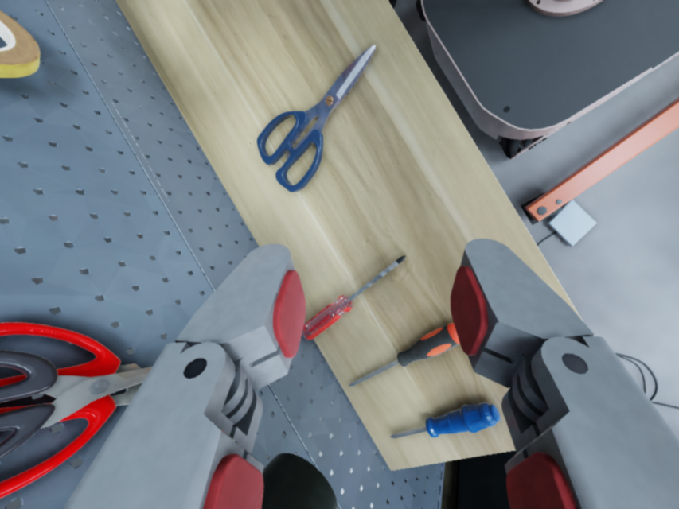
[request] how far is it the dark blue handled scissors seen at (337, 93) to the tape roll seen at (19, 47)
[reply] 27 centimeters
[request] What distance is the blue-grey square box seen at (573, 214) from the camera at?
[reply] 66 centimeters
[request] Is the red screwdriver seen at (330, 316) less than 17 centimeters out from the lens? (Y/N)
[reply] N
